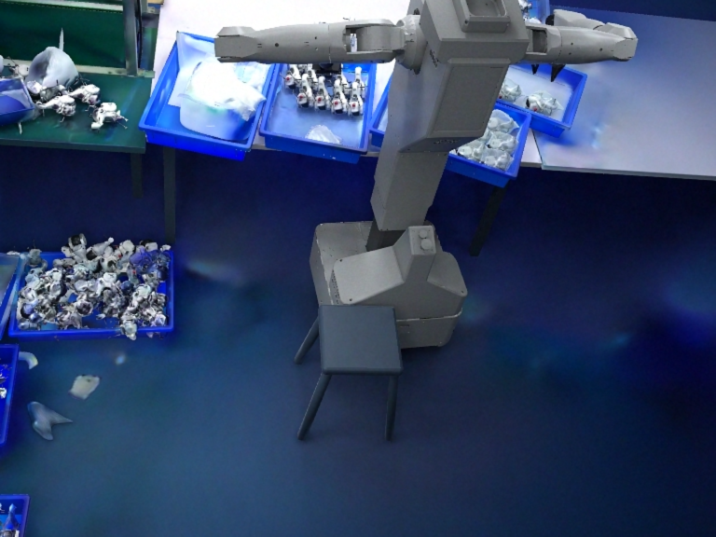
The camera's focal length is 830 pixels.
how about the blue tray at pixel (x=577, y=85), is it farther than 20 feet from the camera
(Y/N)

N

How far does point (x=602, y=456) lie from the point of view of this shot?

10 feet

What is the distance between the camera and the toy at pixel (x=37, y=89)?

9 feet

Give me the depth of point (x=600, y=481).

10 feet

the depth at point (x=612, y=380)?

11 feet

